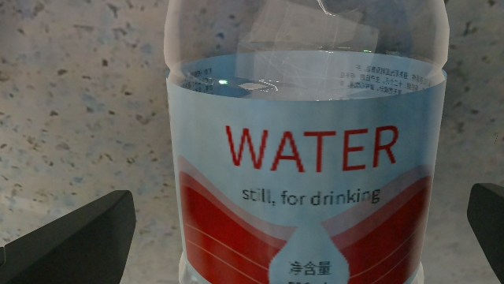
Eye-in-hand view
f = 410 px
Please say distance from gripper finger tip until the surface at [111, 189]. Answer in millimeters. Format: JSON
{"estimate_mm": 78}
What's the lateral misalignment of the surface at [43, 133] relative to the jaws? Answer in millimeters. Format: JSON Positive means right.
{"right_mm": -85}
Sighting down the gripper, is the surface at [5, 156] within 50 millimetres of that line? Format: JSON
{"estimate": false}
Along the tool's pointing axis, how far past the tip is the surface at [5, 156]? Answer in millimeters. Format: JSON
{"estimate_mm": 39}
How far past the fingertips, in the pointing direction, is the surface at [43, 133]? Answer in millimeters. Format: JSON
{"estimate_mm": 40}
